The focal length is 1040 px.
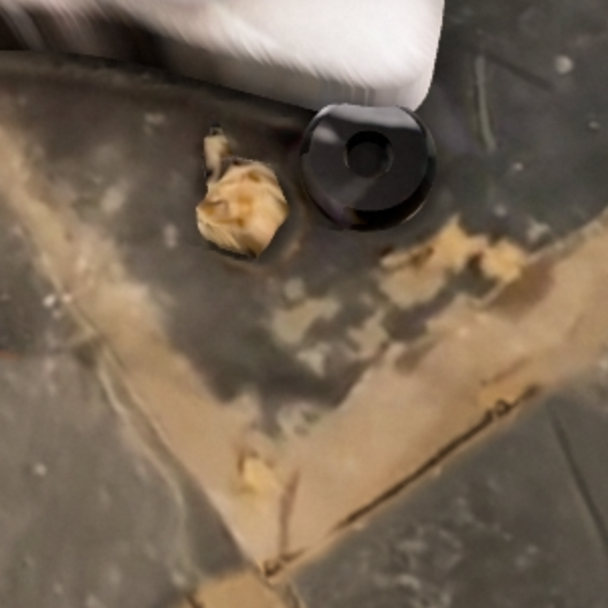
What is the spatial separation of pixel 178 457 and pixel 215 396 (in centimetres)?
3.1

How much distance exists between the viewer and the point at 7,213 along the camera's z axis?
0.506m

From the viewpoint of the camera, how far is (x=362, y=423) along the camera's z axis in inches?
18.94

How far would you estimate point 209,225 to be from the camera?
19.04 inches

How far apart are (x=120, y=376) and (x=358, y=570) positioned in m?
0.139

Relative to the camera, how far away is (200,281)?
49.7 centimetres

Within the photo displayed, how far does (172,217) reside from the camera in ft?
1.653

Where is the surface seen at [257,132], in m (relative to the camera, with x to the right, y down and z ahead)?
(-0.022, -0.084, 0.512)

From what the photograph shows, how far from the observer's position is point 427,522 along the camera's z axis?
471 millimetres

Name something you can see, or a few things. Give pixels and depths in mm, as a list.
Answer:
- black disc (344, 186): 486 mm

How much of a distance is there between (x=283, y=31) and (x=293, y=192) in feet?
0.260

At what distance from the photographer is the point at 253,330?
49.1 cm

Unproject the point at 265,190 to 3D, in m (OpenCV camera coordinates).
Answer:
(-0.017, -0.053, 0.489)

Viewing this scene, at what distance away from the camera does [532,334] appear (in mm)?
488
